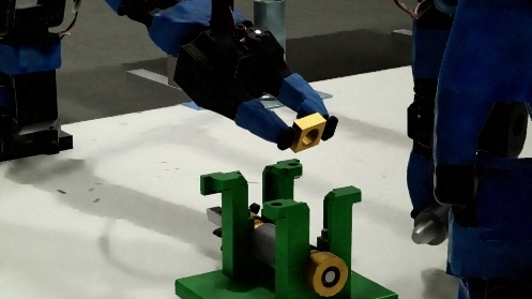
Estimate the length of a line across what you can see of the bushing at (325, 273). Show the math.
Real span ≈ 2.5 cm
Edge pixels: (318, 293), (333, 254)
Span in the image = √((333 - 318)² + (293 - 254)²) = 42 px
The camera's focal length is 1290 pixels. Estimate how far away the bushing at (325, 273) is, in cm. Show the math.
Distance = focal length · real span / span in the image = 1290 · 2.5 / 42 = 76.8 cm
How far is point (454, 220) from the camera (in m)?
0.631
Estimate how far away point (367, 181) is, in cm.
107.1
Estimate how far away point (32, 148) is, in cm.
116.2
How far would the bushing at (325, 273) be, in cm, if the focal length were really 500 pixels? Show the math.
Distance = focal length · real span / span in the image = 500 · 2.5 / 42 = 29.8 cm
